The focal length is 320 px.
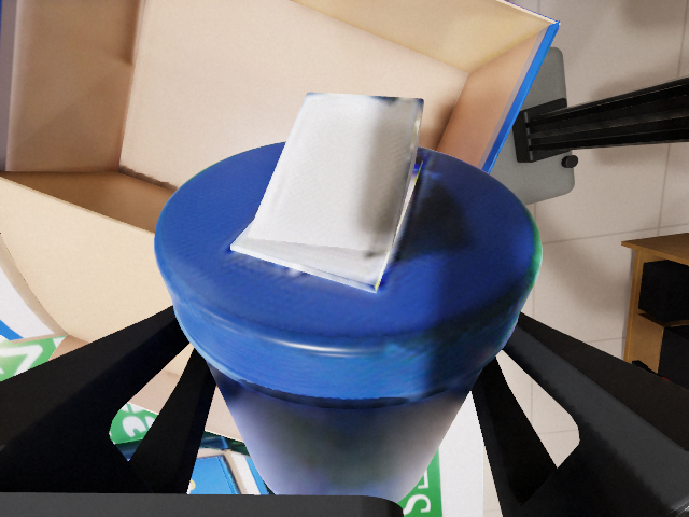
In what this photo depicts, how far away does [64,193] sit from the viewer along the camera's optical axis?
0.735 ft

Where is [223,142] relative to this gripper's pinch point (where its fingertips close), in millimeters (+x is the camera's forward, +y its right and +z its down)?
(192, -118, -125)

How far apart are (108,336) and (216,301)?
39 millimetres

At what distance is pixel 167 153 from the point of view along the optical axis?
12.34 inches

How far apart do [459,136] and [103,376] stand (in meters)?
0.28

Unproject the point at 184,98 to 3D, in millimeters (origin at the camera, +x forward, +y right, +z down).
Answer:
(300, -150, -150)

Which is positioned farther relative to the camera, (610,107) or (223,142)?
(610,107)

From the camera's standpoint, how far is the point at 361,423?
6.1 cm

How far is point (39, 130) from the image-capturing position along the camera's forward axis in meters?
0.23

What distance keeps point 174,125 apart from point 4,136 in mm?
123

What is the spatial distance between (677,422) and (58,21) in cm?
35.0

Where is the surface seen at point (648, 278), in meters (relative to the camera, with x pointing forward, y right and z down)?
(1.253, 1.191, 0.078)

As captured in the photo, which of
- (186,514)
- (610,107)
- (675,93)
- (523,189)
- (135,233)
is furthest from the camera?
(523,189)

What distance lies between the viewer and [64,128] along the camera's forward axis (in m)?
0.25

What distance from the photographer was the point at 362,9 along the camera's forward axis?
24.5 cm

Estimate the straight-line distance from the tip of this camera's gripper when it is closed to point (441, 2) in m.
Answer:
0.20

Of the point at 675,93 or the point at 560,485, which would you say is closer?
the point at 560,485

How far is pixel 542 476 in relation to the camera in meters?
0.09

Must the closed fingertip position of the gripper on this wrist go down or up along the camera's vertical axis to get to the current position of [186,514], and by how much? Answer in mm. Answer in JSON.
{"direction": "down", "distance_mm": 16}

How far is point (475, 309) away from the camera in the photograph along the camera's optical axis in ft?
0.17

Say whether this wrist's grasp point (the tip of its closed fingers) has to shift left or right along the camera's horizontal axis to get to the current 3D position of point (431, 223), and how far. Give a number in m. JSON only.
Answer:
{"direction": "right", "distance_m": 0.019}

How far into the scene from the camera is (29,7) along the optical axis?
0.20 m

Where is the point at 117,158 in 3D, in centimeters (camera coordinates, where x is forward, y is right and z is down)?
(31.2, -22.1, -9.7)

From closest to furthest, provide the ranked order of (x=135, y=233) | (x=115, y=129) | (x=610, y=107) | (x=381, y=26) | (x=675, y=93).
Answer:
(x=135, y=233), (x=381, y=26), (x=115, y=129), (x=675, y=93), (x=610, y=107)

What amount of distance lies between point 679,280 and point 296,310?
1661 mm

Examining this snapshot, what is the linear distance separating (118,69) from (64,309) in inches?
8.61

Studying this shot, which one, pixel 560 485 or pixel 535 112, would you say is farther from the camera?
pixel 535 112
